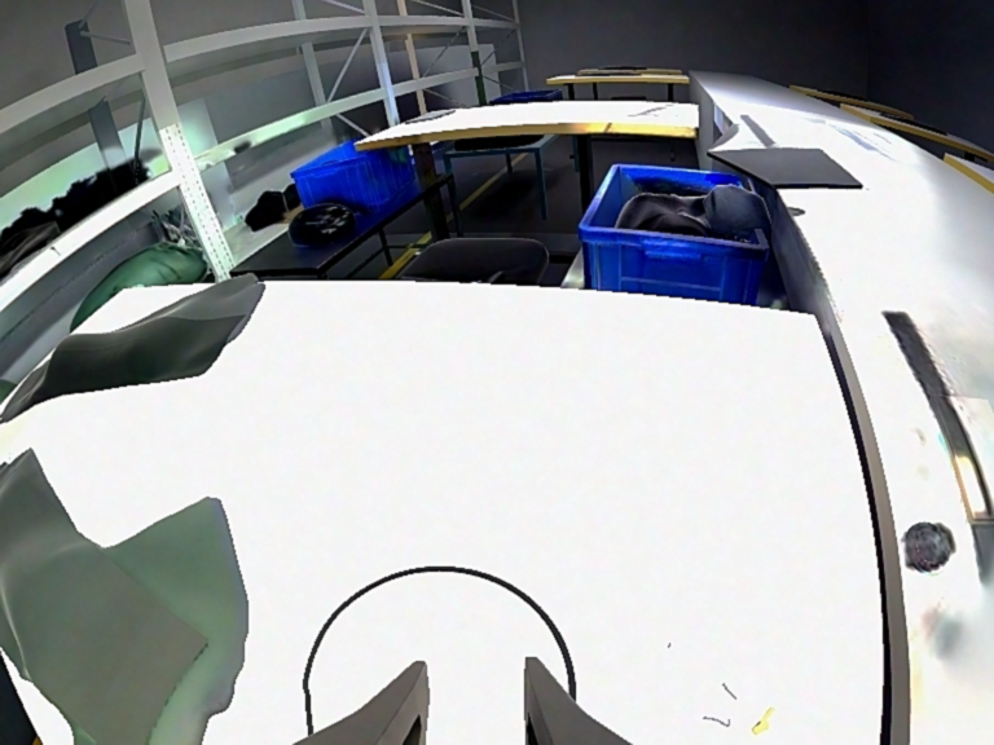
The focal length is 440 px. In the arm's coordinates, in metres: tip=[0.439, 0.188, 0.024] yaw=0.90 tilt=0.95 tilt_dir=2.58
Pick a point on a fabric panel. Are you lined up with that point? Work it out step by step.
Fabric panel: at (113, 668)
Where the gripper would land if lowered straight down: (515, 713)
Offset right in the image ≈ -0.253 m
Offset up in the image ≈ -0.022 m (as if seen from straight overhead; perspective puts the point's pixel above the landing spot)
Image right, in the arm's axes = (cos(yaw), sin(yaw)) = (cos(0.90), sin(0.90)) = (0.622, 0.783)
Image up, in the arm's axes = (-sin(yaw), cos(yaw)) = (-0.783, 0.622)
Move = offset right · image right + offset up · image up = -0.253 · (0.622, 0.783) + (-0.022) · (-0.783, 0.622) = (-0.140, -0.212) m
Target = tip + move = (0.439, 0.188) + (-0.140, -0.212) = (0.299, -0.024) m
Length of the move = √((-0.140)² + (-0.212)²) = 0.254 m
Lined up (within 0.02 m)? 0.254 ≥ 0.02, so no
